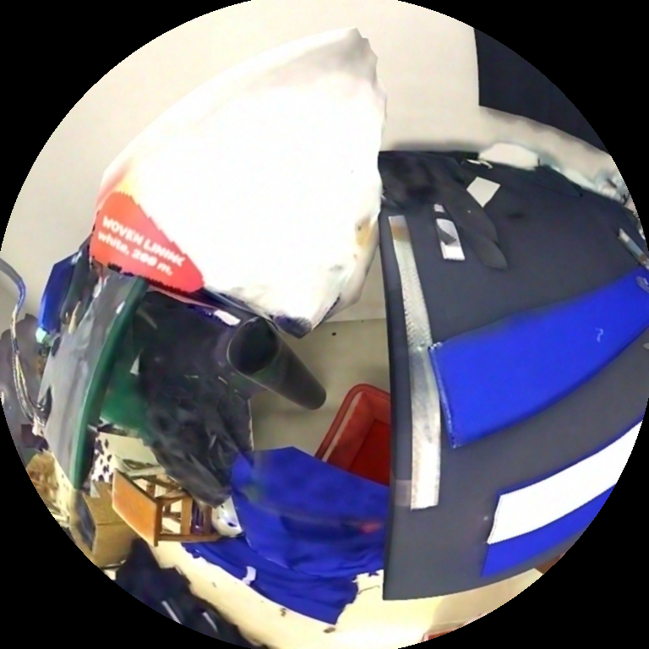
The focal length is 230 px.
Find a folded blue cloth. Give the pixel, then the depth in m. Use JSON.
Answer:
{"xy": [482, 378], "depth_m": 0.184}

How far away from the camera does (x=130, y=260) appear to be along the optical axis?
1.142 feet

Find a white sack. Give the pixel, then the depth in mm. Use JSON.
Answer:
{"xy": [255, 155], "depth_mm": 208}

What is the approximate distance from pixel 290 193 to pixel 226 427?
0.567 metres

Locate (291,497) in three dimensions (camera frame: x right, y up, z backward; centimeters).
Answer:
(-8.1, -42.8, -45.2)

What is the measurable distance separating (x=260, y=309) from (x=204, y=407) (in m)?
0.368

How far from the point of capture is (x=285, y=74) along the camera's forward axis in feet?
0.398

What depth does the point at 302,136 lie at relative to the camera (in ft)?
0.637

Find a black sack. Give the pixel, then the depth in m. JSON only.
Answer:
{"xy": [196, 450], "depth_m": 0.559}

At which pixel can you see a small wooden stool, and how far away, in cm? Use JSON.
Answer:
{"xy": [146, 509], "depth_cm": 44.1}

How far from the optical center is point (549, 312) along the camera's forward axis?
189 mm

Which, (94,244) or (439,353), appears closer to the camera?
(439,353)

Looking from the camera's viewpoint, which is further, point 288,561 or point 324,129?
point 288,561

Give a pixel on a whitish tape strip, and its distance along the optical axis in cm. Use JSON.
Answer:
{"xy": [425, 395], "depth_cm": 20.2}

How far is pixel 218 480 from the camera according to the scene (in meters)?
0.577

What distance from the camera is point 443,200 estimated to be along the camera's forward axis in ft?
1.101

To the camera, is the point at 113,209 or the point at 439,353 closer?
the point at 439,353

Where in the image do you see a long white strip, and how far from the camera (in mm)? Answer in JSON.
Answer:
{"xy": [504, 512], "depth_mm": 113}

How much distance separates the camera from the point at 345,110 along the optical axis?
0.169 m

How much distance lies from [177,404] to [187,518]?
1.913 ft

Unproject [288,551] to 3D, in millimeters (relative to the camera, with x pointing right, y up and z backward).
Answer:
(-92, -582, -377)

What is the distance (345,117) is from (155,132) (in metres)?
0.229

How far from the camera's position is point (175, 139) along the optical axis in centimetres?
16.4
